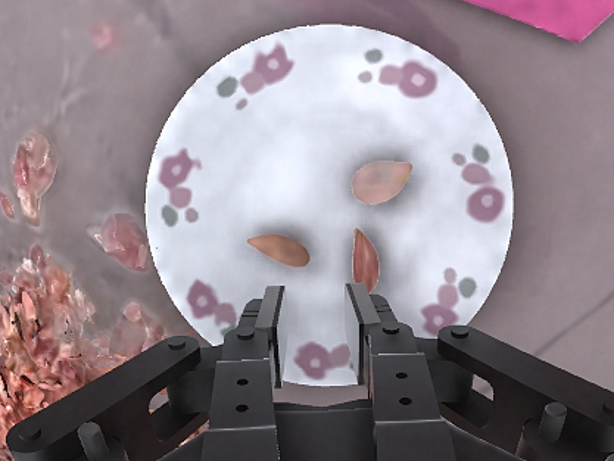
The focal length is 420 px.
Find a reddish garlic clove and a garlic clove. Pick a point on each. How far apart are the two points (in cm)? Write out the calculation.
Reddish garlic clove: at (368, 273), depth ≈ 17.7 cm
Garlic clove: at (385, 187), depth ≈ 16.7 cm
Difference in the image plane ≈ 3.7 cm
Depth difference = 17.7 − 16.7 = 1.0 cm
Distance = √(difference in the image plane² + depth difference²) = √(3.7² + 1.0²) = 3.8 cm
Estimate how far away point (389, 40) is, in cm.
15.3
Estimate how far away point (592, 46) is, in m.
0.172
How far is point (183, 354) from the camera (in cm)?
10.0
